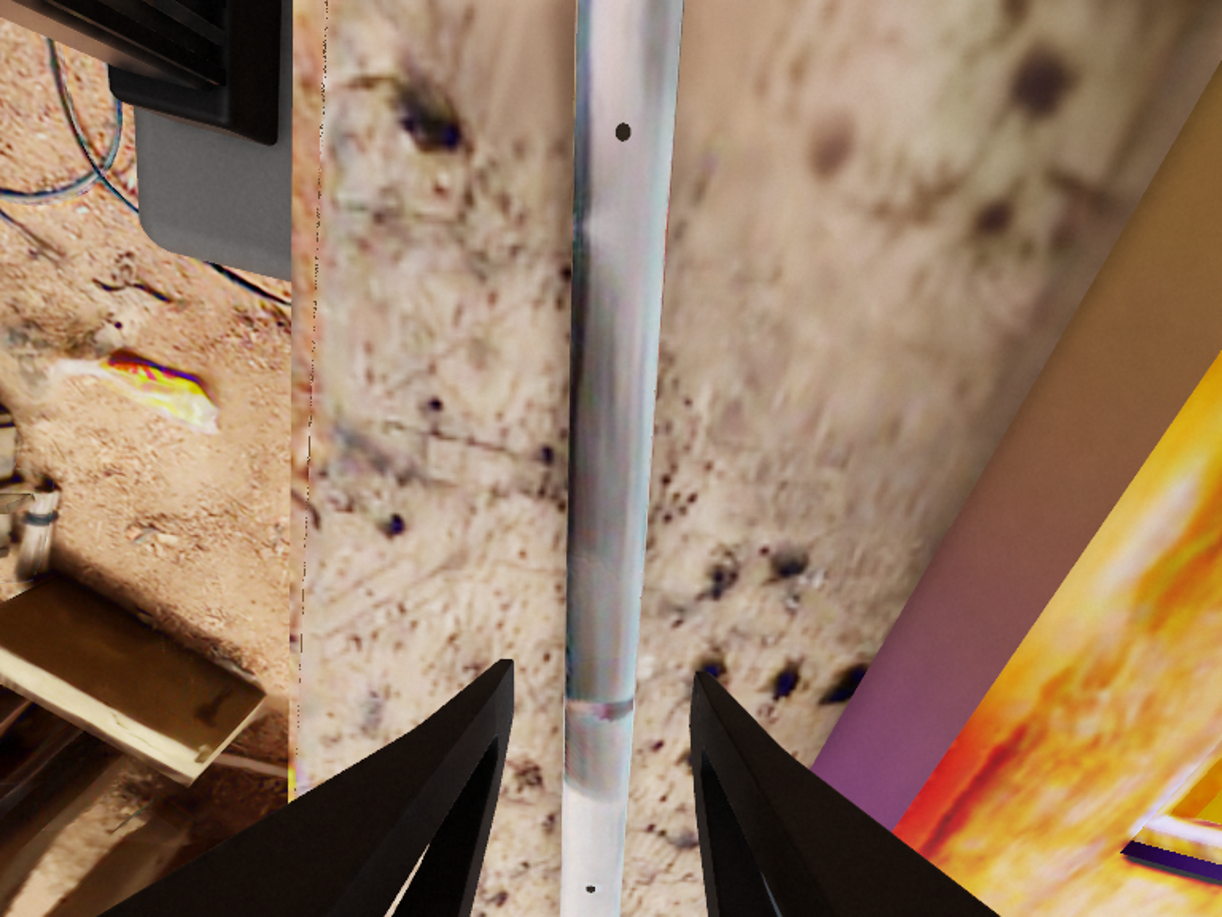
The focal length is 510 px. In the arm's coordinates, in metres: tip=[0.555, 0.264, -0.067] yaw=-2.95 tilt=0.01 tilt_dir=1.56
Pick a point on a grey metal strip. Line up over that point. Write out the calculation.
Grey metal strip: at (605, 440)
Spot straight below the gripper: (605, 650)
Gap right in the image ≈ -0.002 m
Gap up in the image ≈ 0.052 m
Image right, in the arm's axes = (cos(yaw), sin(yaw)) = (cos(-2.95), sin(-2.95)) = (-0.982, -0.190)
Image up, in the arm's axes = (-sin(yaw), cos(yaw)) = (0.190, -0.982)
Move = gap right × image right + gap up × image up = -0.002 × (-0.982, -0.190) + 0.052 × (0.190, -0.982) = (0.012, -0.051) m
Goal = tip + move = (0.555, 0.264) + (0.012, -0.051) = (0.567, 0.213) m
Length of the move = √(0.012² + (-0.051)²) = 0.052 m
Lined up to begin with (within 0.02 m)? 0.052 ≥ 0.02, so no
